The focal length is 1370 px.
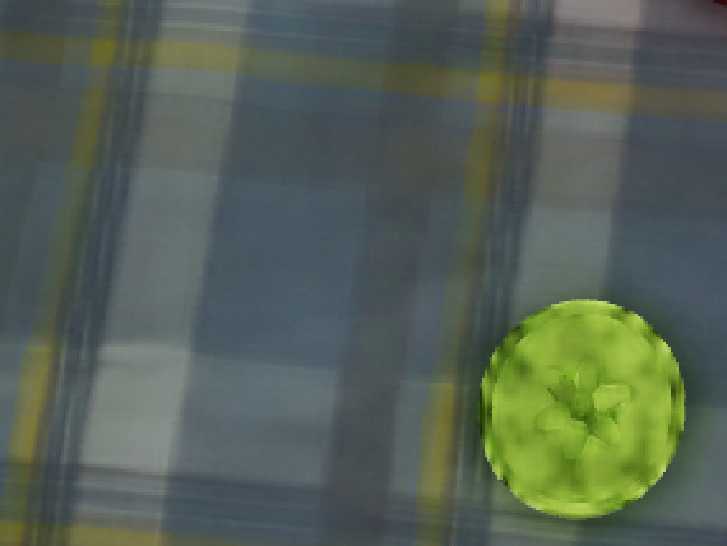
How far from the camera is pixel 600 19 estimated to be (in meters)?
0.311

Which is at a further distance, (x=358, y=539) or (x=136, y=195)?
(x=136, y=195)

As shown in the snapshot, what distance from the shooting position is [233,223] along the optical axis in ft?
1.026

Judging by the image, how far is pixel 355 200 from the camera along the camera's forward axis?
1.018 ft

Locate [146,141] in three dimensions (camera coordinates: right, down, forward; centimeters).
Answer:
(-4.8, -2.9, 31.9)

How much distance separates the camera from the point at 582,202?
30.4cm

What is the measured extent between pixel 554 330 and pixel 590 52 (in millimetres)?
66

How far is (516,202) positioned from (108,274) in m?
0.092

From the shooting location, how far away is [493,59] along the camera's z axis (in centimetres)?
31.3

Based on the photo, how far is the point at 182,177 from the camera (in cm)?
31.6

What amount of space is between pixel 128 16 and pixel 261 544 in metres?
0.124

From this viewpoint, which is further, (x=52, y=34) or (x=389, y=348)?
(x=52, y=34)

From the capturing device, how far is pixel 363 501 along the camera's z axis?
297mm

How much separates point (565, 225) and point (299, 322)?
6.2 cm

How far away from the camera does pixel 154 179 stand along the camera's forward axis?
317 mm

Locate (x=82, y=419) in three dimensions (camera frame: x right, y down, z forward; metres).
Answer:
(-0.060, 0.032, 0.307)

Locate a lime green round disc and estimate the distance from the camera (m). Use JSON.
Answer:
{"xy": [608, 406], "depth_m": 0.288}
